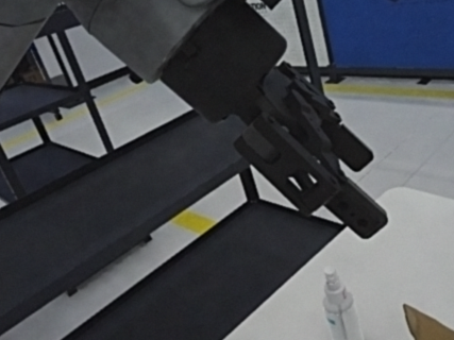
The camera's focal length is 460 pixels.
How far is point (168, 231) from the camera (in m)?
2.08
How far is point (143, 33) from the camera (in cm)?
25.4
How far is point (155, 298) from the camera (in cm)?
112.7
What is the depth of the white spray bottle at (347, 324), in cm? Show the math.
Physical size ~ 3.8 cm
Edge pixels: (329, 329), (359, 321)
Apparent size = sqrt((359 - 329)**2 + (329 - 321)**2) = 31 px
Distance = focal length * physical size / apparent size = 460 * 3.8 / 31 = 56.4 cm
